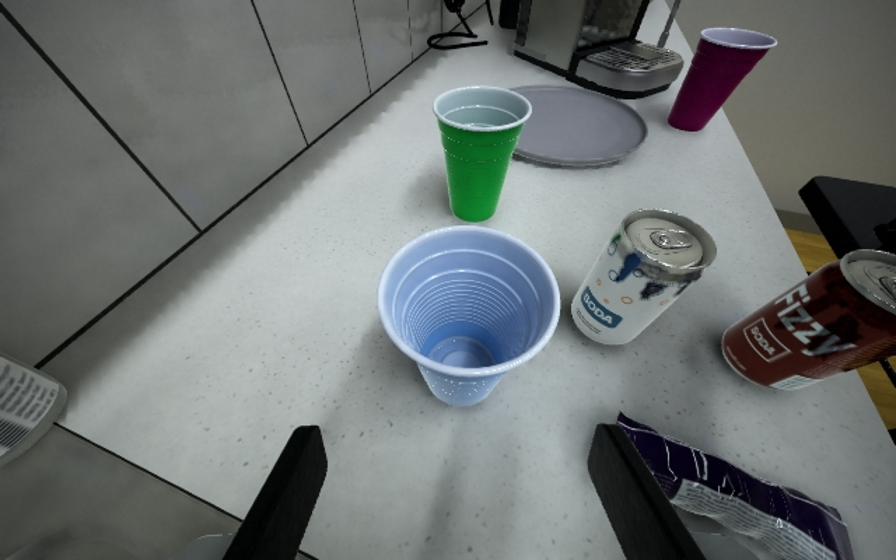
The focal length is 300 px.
width (the white soda can located at column 604, row 307) (inches): 2.3
closer to camera (the gray plate located at column 581, row 116 vs the green plastic cup located at column 469, row 149): green plastic cup
Distance (the magenta plastic cup located at column 711, row 66, the gray plate located at column 581, row 116) (inches): 6.7
the drink can located at column 804, row 345/the magenta plastic cup located at column 711, row 66 farther from lens: magenta plastic cup
